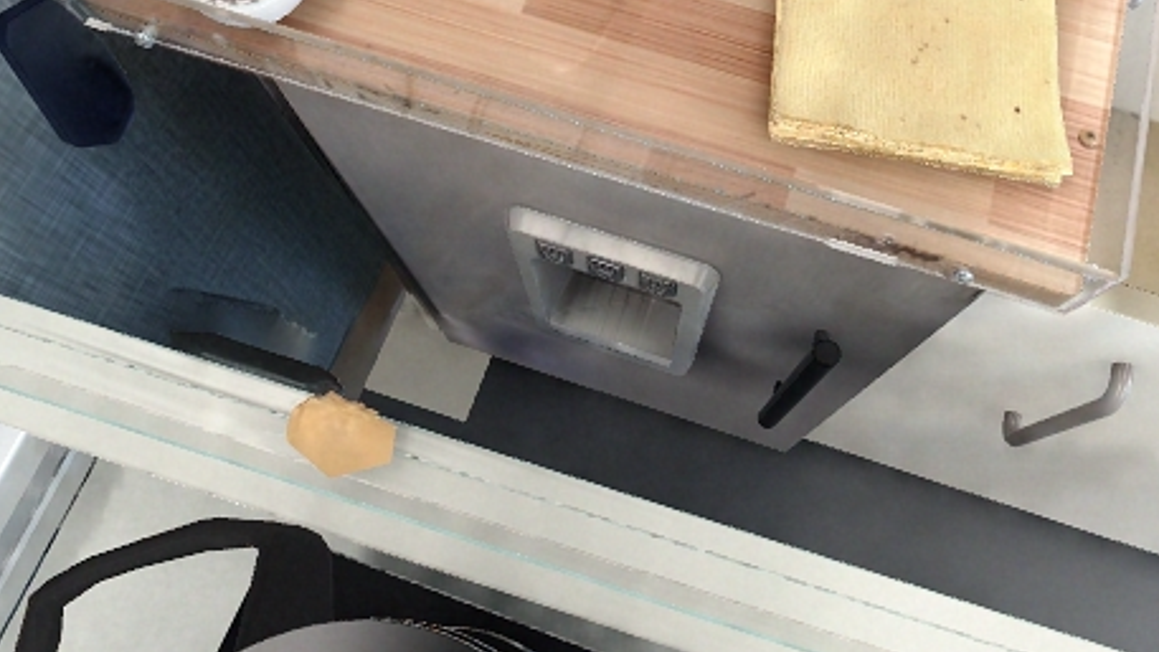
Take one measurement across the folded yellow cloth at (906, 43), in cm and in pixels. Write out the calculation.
Actual span ≈ 10.3 cm
Endpoints: (776, 25), (1056, 64)
Span in the image = √((1056 − 776)² + (64 − 25)²) = 283 px
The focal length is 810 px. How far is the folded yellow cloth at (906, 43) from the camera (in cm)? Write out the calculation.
Distance from the camera = focal length × actual span ÷ span in the image = 810 × 10.3 ÷ 283 = 29.5 cm
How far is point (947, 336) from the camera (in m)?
0.431
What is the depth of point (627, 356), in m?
0.565
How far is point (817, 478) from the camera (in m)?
0.761
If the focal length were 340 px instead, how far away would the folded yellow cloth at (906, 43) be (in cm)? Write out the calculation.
Distance from the camera = focal length × actual span ÷ span in the image = 340 × 10.3 ÷ 283 = 12.4 cm
